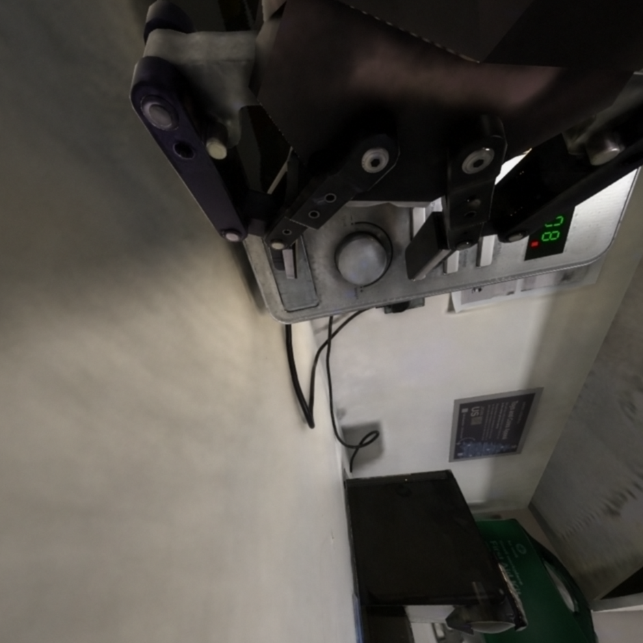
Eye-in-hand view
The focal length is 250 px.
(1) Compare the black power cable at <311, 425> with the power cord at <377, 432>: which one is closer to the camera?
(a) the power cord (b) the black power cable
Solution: b
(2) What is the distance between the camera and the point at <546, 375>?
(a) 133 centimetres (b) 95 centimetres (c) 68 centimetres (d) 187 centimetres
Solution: c
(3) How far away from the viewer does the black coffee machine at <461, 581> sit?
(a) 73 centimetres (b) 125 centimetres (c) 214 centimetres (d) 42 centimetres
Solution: d
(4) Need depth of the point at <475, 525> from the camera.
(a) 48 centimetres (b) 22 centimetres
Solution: a
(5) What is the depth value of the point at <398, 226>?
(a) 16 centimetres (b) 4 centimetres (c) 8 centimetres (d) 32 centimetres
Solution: a
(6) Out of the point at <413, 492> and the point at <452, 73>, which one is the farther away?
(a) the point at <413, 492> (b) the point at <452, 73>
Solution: a
